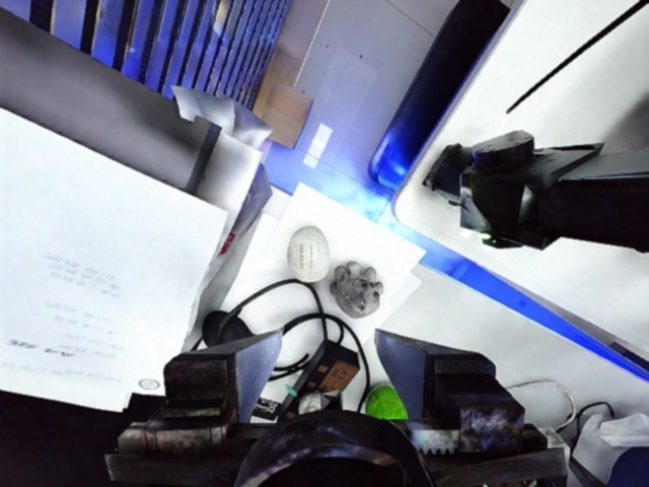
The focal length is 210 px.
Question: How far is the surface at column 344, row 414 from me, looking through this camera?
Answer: around 2.5 inches

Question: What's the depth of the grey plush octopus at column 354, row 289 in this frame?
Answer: around 11.0 inches

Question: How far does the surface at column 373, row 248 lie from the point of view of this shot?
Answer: around 12.4 inches

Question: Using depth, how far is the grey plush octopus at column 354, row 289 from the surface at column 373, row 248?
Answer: around 2.9 inches

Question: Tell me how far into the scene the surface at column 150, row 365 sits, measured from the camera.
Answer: around 9.3 inches

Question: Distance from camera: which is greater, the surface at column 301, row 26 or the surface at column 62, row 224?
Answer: the surface at column 301, row 26

